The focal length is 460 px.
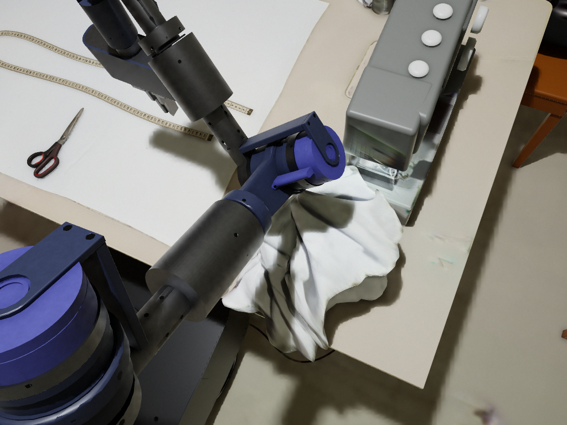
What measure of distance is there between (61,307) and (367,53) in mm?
934

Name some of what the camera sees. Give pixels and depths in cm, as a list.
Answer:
- cream measuring tape [78, 86]: 111.2 cm

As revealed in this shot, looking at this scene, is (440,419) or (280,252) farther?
(440,419)

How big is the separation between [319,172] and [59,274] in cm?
34.9

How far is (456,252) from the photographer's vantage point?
0.867 metres

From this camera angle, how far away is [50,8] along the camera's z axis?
3.999 feet

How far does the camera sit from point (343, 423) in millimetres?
1525

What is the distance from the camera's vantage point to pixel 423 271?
0.862m

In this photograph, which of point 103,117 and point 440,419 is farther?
point 440,419

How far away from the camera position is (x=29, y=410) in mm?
305

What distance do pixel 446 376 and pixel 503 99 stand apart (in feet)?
3.214

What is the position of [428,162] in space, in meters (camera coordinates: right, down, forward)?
(0.269, -0.092, 0.843)

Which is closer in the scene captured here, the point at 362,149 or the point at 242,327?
the point at 362,149

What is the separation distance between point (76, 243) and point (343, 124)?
0.752 meters

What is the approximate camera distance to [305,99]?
102.6 centimetres

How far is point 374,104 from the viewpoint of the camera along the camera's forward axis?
67.4cm

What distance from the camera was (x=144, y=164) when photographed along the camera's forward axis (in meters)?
1.015

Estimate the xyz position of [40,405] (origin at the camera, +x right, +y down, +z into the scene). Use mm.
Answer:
(-162, 129, 304)
